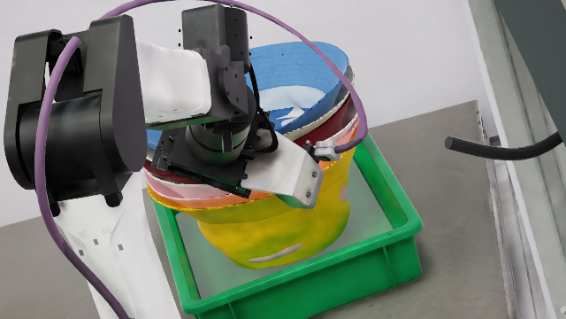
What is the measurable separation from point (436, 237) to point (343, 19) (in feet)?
1.185

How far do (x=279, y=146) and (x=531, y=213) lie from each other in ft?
2.351

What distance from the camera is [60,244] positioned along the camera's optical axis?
1428mm

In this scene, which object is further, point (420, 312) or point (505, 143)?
point (420, 312)

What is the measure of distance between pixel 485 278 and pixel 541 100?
0.789 metres

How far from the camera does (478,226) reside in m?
1.972

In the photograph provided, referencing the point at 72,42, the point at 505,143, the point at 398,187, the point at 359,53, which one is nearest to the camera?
the point at 505,143

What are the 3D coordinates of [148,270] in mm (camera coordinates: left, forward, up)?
(104, 1473, -85)

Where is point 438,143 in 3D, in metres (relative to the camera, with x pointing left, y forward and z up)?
(-0.177, 2.178, 0.018)

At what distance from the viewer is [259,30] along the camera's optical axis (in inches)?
88.13

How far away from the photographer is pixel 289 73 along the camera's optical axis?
207.3cm

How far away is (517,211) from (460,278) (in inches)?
8.36

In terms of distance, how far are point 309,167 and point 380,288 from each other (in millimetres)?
161

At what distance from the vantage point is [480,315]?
1.812 m

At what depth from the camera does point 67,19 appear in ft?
7.336

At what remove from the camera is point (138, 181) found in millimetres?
1464

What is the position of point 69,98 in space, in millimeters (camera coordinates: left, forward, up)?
(166, 1485, 47)

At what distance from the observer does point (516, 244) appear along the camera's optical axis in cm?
198.5

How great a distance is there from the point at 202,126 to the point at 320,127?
0.220 meters

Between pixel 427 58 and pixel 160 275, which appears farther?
pixel 427 58

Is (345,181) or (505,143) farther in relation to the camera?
(345,181)

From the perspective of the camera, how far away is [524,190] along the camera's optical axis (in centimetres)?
112.2

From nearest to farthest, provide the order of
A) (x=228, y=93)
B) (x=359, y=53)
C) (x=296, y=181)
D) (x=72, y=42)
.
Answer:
(x=72, y=42), (x=228, y=93), (x=296, y=181), (x=359, y=53)
